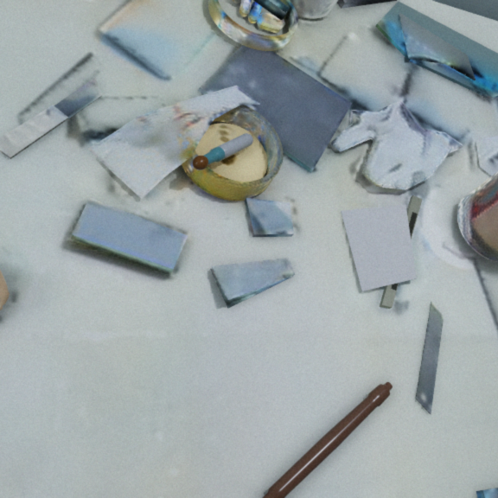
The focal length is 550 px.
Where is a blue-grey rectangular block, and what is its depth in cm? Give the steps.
Pixel: (141, 242)
Edge pixels: (80, 217), (178, 256)
Size in pixels = √((178 - 80)² + (256 - 217)²) = 105 px
Physical size ≈ 7.5 cm
Depth = focal length · physical size / size in pixels = 550 · 7.5 / 105 = 39.3 cm
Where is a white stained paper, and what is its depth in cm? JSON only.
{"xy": [124, 155], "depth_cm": 43.1}
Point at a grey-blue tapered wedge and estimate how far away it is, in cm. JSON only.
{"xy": [258, 280], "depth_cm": 43.1}
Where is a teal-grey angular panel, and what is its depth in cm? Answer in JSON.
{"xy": [492, 67], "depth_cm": 70.8}
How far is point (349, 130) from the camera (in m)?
0.55
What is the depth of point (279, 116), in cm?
52.0
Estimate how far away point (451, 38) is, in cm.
69.9
